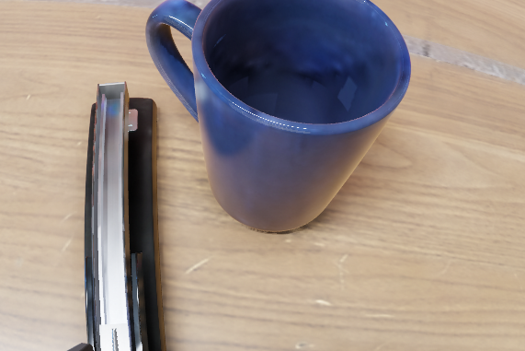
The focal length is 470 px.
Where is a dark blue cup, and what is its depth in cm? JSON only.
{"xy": [302, 51], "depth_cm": 21.1}
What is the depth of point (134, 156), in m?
0.230
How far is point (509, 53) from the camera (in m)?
0.339
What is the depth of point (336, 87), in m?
0.220
